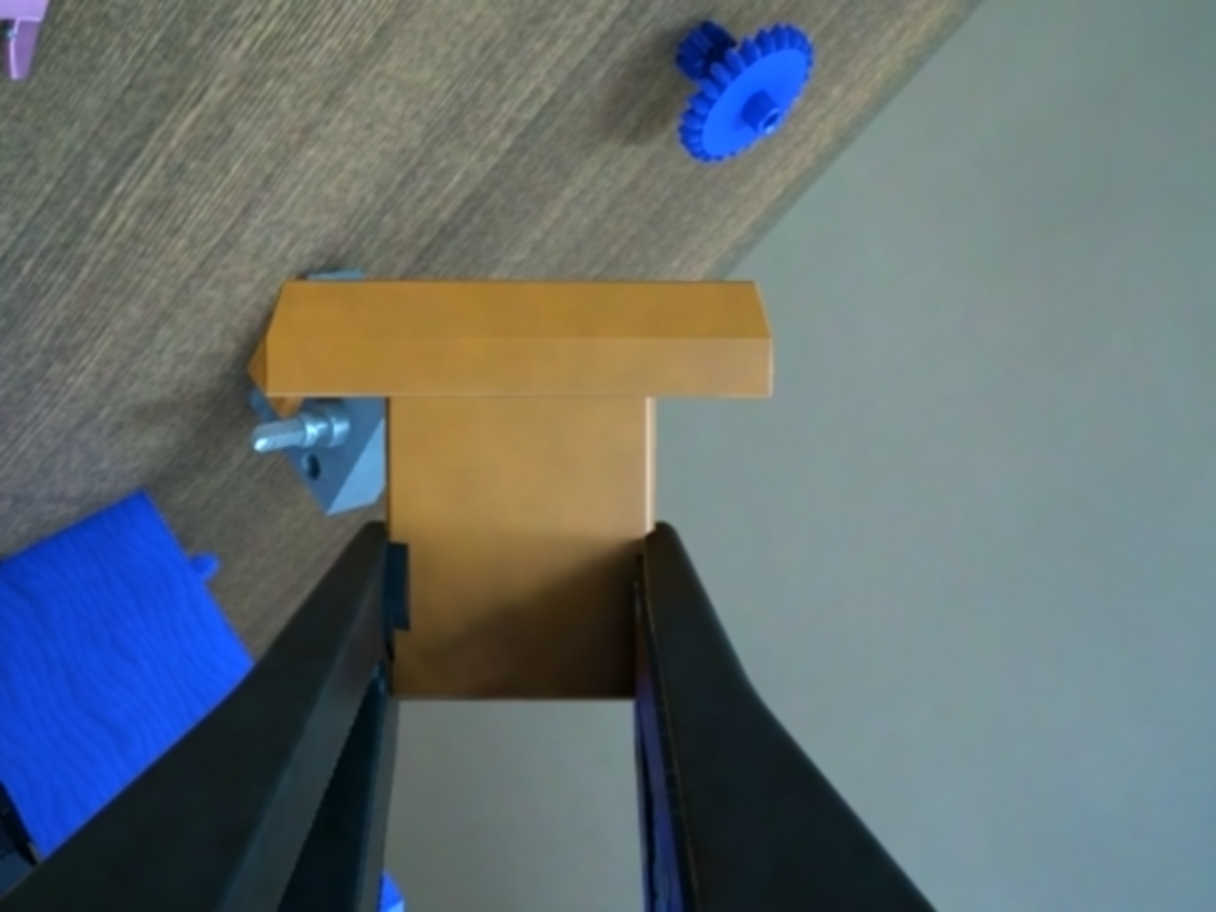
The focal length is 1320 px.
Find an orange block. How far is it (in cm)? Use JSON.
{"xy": [525, 441], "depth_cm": 13.5}
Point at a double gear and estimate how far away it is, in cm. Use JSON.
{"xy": [776, 63], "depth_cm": 51.5}
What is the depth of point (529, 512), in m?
0.136
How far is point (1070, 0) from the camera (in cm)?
65.8
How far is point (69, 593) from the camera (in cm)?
52.3
